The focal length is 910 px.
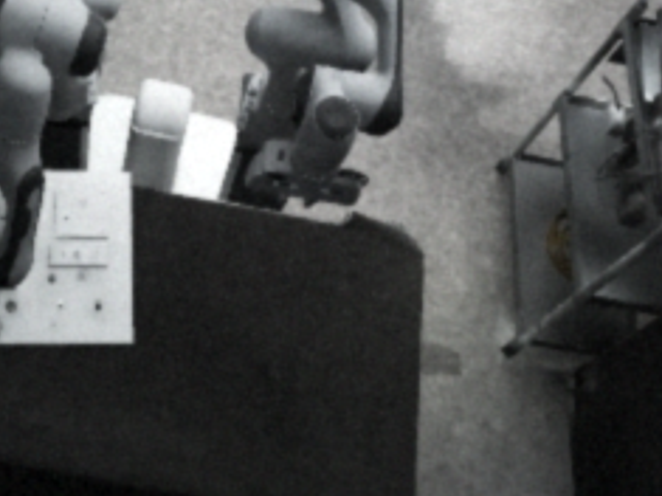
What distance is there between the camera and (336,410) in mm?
1826

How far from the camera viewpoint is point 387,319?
1.937 m

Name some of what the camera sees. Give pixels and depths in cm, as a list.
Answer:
- cart [556, 283]: 291.4 cm

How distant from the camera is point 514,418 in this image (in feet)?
9.179

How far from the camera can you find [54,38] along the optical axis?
4.338 ft

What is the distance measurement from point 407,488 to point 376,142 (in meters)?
1.529

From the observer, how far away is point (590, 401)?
2.647 meters

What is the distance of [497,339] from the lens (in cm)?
289.4

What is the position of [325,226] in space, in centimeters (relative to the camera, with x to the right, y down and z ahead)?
(-1.4, -4.6, 199.3)

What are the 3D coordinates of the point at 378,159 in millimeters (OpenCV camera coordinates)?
(157, -296, 3069)

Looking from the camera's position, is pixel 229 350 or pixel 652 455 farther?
pixel 652 455

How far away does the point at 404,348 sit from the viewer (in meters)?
1.920

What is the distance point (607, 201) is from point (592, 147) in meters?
0.175

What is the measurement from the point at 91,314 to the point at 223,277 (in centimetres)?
28.4

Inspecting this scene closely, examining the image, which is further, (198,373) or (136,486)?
(198,373)

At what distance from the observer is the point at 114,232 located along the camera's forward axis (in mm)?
1852

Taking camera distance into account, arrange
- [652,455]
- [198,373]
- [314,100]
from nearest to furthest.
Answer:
[314,100]
[198,373]
[652,455]

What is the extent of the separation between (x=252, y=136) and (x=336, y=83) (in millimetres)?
558
